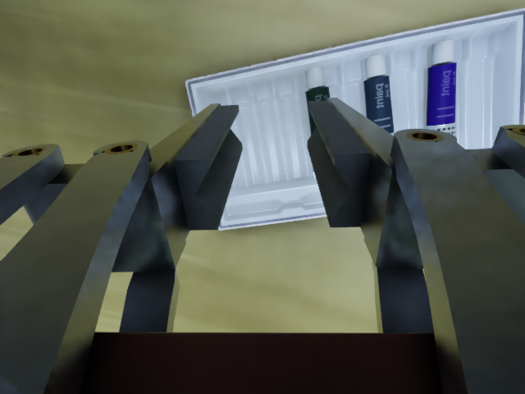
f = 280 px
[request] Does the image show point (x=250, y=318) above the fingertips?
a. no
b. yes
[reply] a.
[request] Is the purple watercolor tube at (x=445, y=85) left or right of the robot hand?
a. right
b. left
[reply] a.
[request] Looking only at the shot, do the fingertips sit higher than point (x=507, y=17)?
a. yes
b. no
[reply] b.
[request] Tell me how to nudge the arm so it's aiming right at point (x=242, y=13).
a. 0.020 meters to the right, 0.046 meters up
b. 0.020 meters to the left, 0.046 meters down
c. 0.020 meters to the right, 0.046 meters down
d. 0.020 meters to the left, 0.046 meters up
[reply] d.
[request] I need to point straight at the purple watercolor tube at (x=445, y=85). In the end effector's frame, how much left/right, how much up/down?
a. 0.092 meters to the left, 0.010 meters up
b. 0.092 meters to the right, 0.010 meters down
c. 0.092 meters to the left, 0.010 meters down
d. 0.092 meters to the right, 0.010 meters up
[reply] d.
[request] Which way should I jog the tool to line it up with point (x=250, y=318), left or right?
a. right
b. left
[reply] b.
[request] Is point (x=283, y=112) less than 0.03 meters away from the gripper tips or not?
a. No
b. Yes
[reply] a.
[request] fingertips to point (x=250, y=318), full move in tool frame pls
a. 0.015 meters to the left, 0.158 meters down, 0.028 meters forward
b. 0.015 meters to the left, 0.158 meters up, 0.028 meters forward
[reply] a.
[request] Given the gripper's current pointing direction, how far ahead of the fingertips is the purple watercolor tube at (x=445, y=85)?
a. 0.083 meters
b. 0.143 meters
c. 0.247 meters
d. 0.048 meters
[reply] d.
